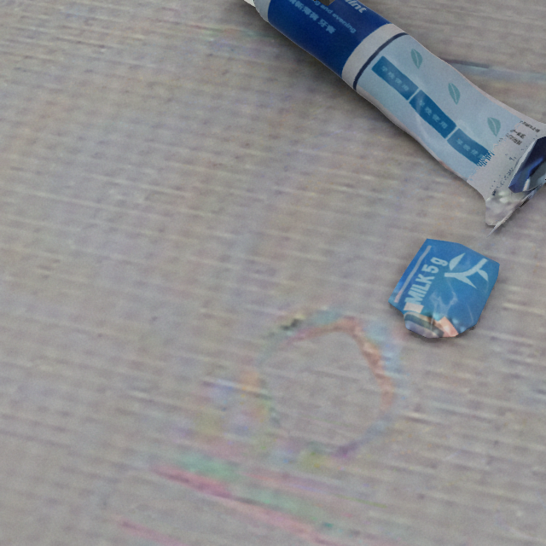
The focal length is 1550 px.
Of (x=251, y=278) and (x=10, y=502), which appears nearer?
(x=10, y=502)

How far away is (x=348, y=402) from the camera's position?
2.222 ft

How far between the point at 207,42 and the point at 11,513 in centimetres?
27.0

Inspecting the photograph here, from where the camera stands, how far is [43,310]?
71.9 centimetres

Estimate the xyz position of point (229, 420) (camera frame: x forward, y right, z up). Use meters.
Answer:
(0.679, -0.019, -0.065)

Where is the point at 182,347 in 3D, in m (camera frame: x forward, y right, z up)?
(0.701, -0.041, -0.034)

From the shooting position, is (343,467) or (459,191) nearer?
(343,467)

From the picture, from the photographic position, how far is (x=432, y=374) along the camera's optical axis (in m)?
0.680

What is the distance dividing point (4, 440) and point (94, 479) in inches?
1.83

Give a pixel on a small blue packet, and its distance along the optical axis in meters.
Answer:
[459, 282], 0.692 meters

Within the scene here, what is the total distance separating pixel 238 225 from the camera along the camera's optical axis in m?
0.733

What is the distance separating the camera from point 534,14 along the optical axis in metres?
0.784

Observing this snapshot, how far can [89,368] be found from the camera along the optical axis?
700mm

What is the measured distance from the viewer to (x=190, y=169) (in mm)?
754

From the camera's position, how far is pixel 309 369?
0.688m

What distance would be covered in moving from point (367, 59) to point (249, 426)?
0.196m

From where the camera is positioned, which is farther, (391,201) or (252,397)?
(391,201)

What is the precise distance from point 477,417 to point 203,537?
128 millimetres
